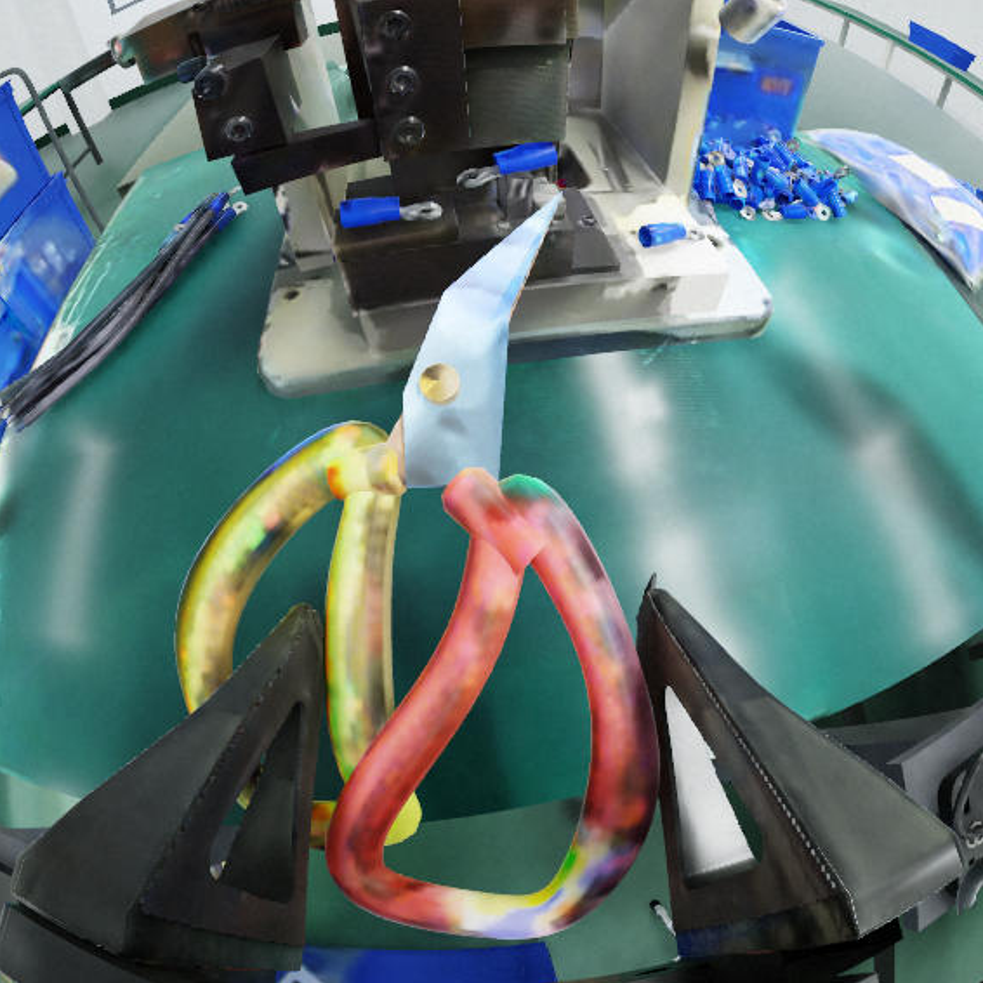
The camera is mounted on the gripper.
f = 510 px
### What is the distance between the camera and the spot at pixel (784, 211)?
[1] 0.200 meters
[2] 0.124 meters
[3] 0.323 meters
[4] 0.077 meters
3

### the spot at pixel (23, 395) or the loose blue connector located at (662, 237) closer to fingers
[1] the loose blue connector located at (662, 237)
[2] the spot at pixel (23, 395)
1

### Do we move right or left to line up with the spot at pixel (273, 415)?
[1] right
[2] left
2

